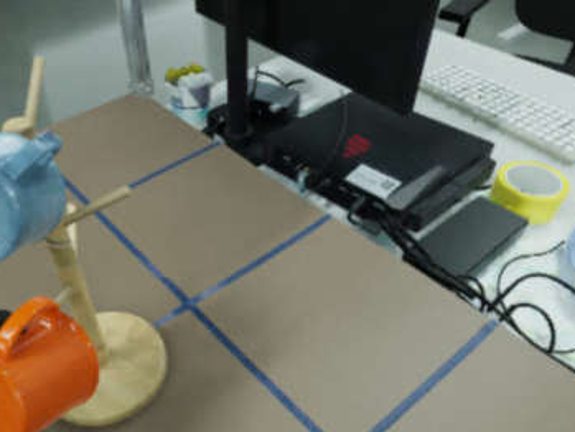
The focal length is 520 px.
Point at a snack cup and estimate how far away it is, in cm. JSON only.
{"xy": [198, 89], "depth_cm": 96.8}
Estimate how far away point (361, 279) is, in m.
0.62
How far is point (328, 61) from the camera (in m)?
0.82
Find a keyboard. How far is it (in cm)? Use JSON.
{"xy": [564, 131], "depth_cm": 92.5}
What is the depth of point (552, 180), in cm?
80.6
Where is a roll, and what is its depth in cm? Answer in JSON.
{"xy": [509, 195], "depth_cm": 78.2}
